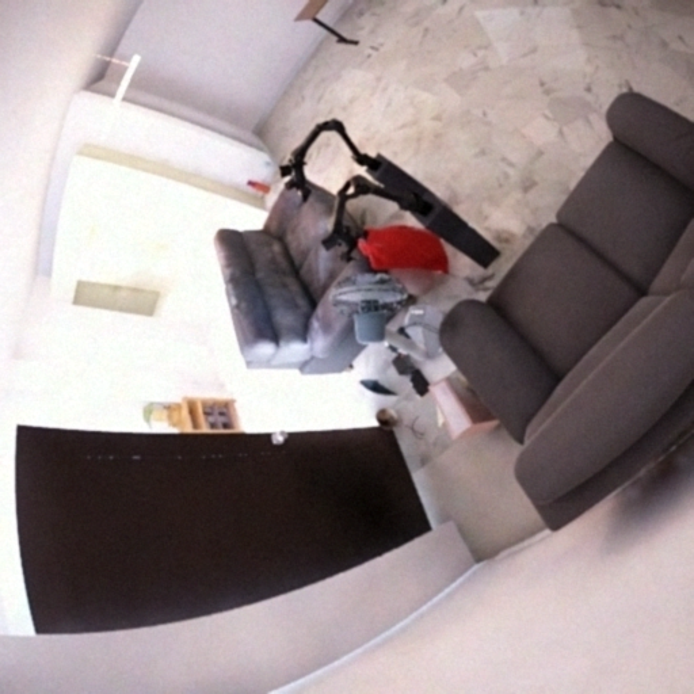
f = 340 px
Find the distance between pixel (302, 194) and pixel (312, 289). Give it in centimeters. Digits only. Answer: 80.0
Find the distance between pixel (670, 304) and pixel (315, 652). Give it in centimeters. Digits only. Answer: 152.6
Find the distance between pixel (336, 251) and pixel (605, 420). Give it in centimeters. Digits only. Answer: 185.0
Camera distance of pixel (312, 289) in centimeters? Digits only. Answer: 229.1
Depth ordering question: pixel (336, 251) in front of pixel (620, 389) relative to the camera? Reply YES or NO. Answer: NO.
